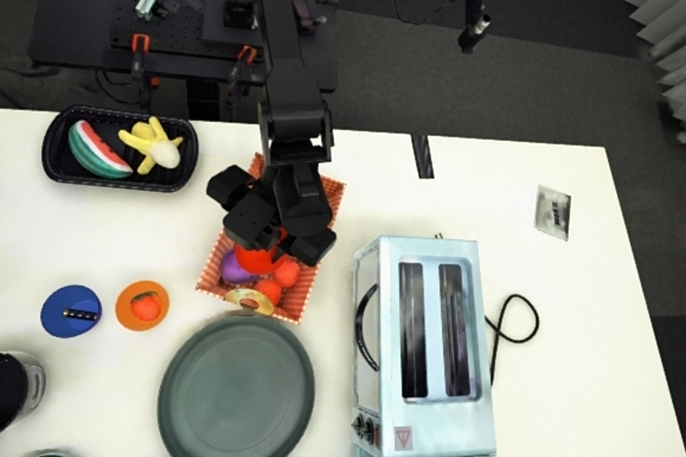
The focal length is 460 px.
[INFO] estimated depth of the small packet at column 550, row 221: 110 cm.
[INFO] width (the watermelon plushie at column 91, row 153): 5 cm.
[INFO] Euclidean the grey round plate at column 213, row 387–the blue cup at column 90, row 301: 25 cm.
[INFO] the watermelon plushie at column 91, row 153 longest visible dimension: 12 cm.
